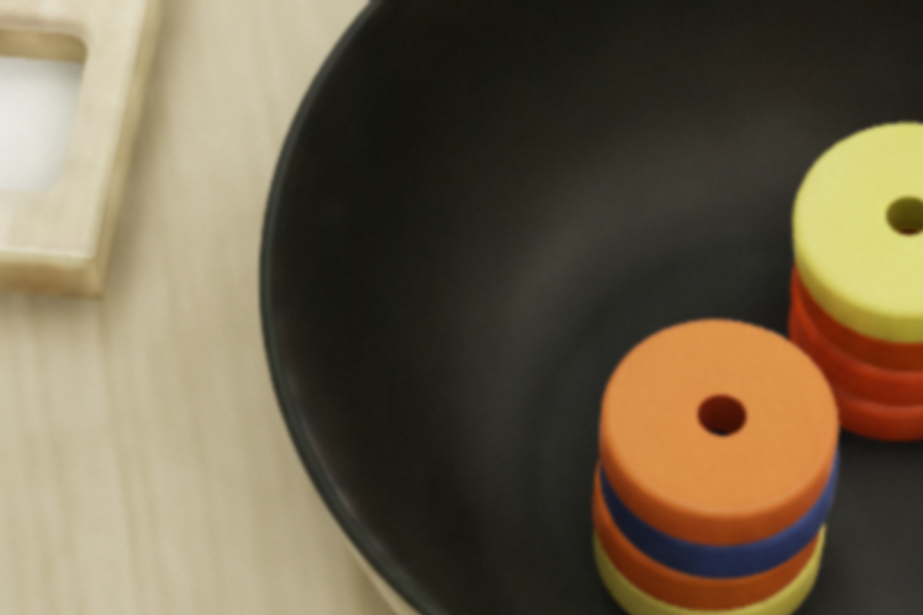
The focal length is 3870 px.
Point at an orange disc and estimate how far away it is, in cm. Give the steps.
Location: (754, 503)
Endpoints: (599, 432), (838, 432)
Span in the image = 838 - 599 = 239 px
True span: about 3.7 cm
Distance = focal length * true span / span in the image = 3870 * 3.7 / 239 = 59.9 cm
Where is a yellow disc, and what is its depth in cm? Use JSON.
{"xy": [910, 177], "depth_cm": 61.7}
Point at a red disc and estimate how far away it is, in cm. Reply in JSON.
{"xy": [896, 423], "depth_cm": 63.4}
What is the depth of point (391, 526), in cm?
61.4
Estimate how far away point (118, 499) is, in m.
0.645
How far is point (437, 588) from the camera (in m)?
0.613
